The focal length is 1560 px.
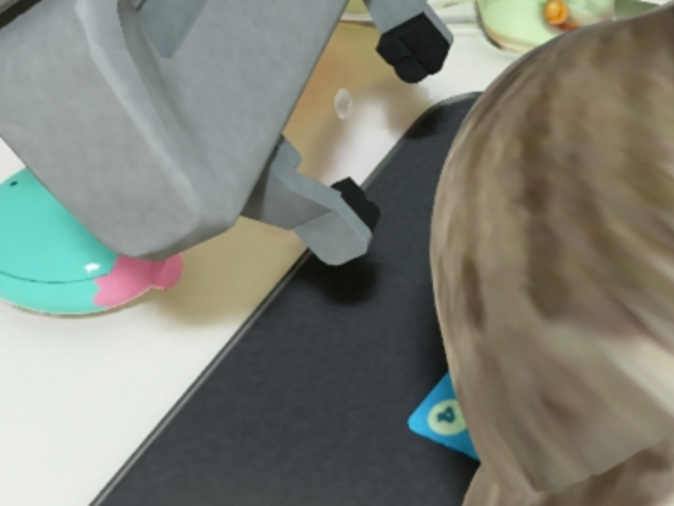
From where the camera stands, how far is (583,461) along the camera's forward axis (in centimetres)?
30.9

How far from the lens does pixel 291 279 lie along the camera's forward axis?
0.550 metres

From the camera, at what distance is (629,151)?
1.047 feet

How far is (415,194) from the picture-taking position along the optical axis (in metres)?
0.575

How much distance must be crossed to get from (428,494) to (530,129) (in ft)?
0.564

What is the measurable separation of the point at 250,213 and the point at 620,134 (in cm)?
14.3

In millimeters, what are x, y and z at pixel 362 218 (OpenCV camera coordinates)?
(7, -10, 448)

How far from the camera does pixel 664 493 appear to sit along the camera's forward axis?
0.295m

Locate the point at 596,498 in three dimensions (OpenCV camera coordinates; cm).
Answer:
(5.0, 4.7, 30.5)

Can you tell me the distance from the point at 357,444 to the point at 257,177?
0.117 m

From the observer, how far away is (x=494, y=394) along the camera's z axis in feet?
1.043

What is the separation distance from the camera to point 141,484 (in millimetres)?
488

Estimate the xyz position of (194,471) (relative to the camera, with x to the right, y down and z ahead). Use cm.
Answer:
(-4.5, 6.8, 48.9)

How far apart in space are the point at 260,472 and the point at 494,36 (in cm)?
23.2

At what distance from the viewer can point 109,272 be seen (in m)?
0.534

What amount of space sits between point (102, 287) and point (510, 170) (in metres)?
0.240

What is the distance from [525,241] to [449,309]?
25 millimetres

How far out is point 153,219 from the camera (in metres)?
0.393
